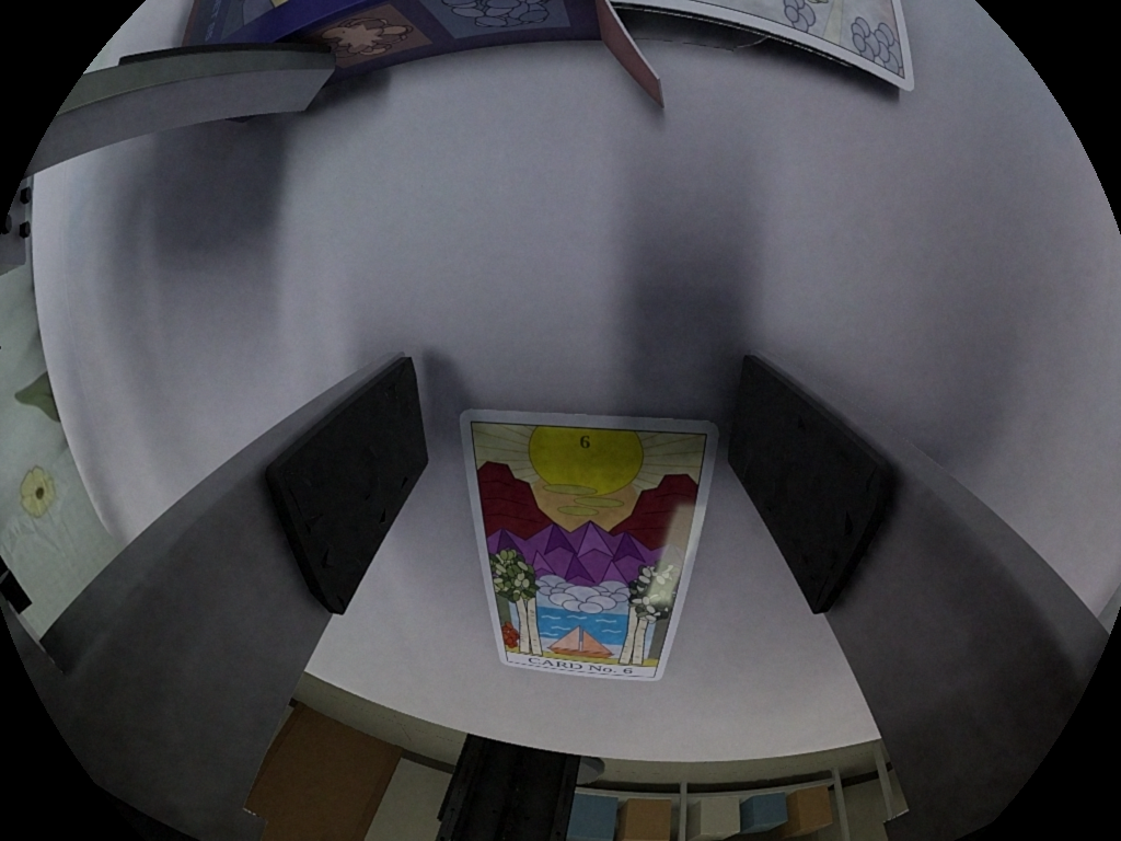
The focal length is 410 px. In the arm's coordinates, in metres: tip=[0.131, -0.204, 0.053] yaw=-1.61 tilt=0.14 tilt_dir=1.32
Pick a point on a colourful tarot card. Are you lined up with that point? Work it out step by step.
Colourful tarot card: pixel (561, 548)
Spot straight below the gripper: (583, 395)
Gap right in the image ≈ -0.005 m
Gap up in the image ≈ -0.041 m
Image right, in the arm's axes = (cos(yaw), sin(yaw)) = (cos(-1.61), sin(-1.61)) = (-0.039, -0.999)
Image up, in the arm's axes = (-sin(yaw), cos(yaw)) = (0.999, -0.039)
Move = gap right * image right + gap up * image up = -0.005 * (-0.039, -0.999) + (-0.041) * (0.999, -0.039) = (-0.041, 0.007) m
Goal = tip + move = (0.131, -0.204) + (-0.041, 0.007) = (0.090, -0.197) m
Length of the move = sqrt((-0.041)^2 + 0.007^2) = 0.042 m
Lined up (within 0.02 m)? 0.042 >= 0.02, so no
